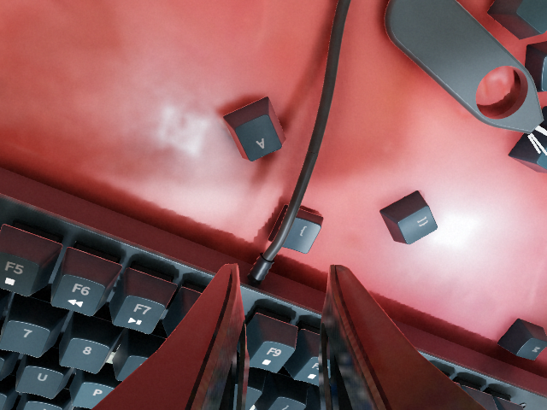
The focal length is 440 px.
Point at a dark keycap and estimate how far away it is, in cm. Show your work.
Position in the image: (402, 217)
Edge pixels: (388, 230), (429, 208)
Size in pixels = √((429 − 388)² + (230 − 208)²) = 47 px
True size ≈ 1.9 cm
Depth = focal length × true size ÷ size in pixels = 440 × 1.9 ÷ 47 = 17.8 cm
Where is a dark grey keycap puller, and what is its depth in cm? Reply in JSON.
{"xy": [430, 39], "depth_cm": 14.8}
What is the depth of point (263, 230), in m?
0.181
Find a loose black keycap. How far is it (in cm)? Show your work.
Position in the image: (255, 141)
Edge pixels: (245, 106), (267, 154)
Size in pixels = √((267 − 245)² + (154 − 106)²) = 53 px
True size ≈ 1.9 cm
Depth = focal length × true size ÷ size in pixels = 440 × 1.9 ÷ 53 = 15.8 cm
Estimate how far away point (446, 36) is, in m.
0.148
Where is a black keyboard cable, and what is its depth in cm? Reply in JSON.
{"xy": [303, 179], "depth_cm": 15.5}
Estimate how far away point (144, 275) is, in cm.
14.6
